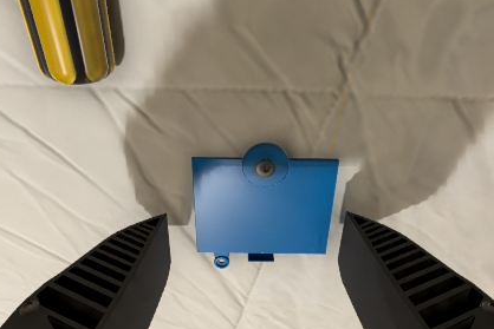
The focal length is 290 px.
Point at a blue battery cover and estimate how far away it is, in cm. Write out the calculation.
Pixel: (279, 219)
Opposite edges: (194, 208), (333, 200)
Span in the image = sqrt((333 - 194)^2 + (208 - 200)^2) = 139 px
Real span ≈ 5.6 cm
Depth = focal length * real span / span in the image = 290 * 5.6 / 139 = 11.7 cm
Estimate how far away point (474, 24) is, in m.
0.086
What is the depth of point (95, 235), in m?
0.131
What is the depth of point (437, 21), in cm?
8.6
